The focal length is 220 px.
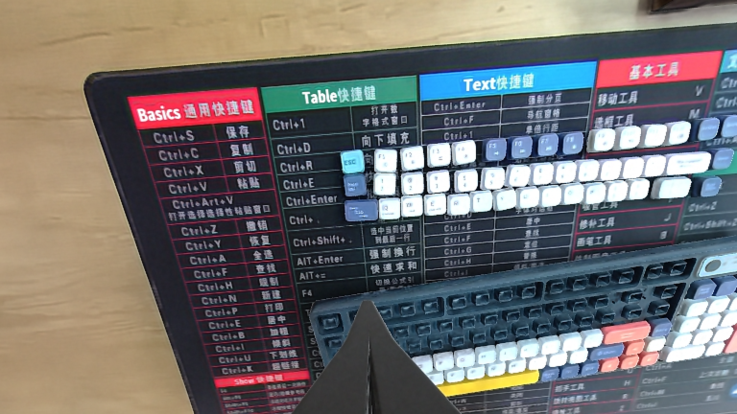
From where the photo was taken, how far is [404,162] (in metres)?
0.17

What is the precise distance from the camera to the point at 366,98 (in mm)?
167

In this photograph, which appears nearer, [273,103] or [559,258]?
[273,103]

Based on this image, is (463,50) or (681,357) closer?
(463,50)

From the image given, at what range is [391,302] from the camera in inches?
6.82

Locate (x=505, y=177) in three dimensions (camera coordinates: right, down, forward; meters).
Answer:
(0.109, -0.023, 0.177)

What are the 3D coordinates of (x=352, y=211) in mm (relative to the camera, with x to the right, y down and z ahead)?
(-13, 3, 176)

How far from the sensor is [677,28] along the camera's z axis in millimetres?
163

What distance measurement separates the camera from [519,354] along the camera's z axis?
0.20 meters

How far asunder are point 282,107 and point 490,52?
0.522ft

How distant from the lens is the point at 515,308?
18.2 cm

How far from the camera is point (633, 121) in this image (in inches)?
6.99

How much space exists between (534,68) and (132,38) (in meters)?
0.29

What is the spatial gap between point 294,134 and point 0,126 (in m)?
0.22

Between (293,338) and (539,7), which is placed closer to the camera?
(539,7)

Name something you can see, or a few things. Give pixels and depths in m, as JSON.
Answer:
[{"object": "backspace keycap", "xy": [692, 160], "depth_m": 0.175}]

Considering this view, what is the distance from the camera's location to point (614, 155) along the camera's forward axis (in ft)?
0.60

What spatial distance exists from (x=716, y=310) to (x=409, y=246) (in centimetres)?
26.9
